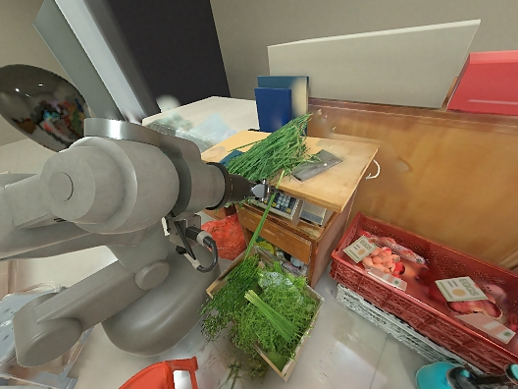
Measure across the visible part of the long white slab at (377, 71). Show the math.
Physical size ~ 27.1 cm
Opposite edges: (373, 31), (381, 103)
Size in pixels = sqrt((381 - 373)**2 + (103 - 31)**2) = 72 px
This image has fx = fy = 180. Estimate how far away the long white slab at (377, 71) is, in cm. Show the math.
Distance from the camera = focal length * physical size / size in pixels = 180 * 27.1 / 72 = 67.8 cm
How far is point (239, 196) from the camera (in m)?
0.30
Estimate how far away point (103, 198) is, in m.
0.14
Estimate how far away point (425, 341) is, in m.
0.75
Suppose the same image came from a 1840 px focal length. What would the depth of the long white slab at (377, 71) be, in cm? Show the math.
Distance from the camera = focal length * physical size / size in pixels = 1840 * 27.1 / 72 = 692.6 cm
